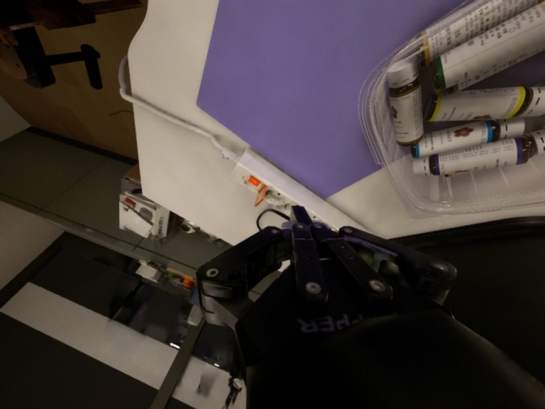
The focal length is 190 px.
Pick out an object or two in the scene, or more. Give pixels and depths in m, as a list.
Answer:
- power cable (209, 135): 0.314 m

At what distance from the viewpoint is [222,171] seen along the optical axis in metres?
0.387

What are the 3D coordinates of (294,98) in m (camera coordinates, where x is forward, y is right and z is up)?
(0.227, 0.027, 0.127)

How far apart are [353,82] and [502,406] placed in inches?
9.21

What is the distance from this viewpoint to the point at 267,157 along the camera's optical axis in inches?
12.31

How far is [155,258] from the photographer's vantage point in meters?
1.366

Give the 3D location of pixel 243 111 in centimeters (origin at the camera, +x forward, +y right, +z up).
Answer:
(26.3, -4.0, 12.9)

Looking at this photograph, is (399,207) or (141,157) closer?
(399,207)

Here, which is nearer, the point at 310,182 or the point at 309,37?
the point at 309,37

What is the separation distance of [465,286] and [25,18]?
689mm

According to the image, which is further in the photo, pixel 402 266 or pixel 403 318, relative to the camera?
pixel 402 266

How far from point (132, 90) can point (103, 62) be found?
1.359m

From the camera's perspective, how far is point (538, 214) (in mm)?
240

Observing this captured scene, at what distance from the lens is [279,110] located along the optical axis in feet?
0.804

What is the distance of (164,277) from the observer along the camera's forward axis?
1533 mm

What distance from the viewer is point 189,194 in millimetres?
512

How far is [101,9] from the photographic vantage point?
0.301 metres

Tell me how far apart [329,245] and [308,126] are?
0.634 ft
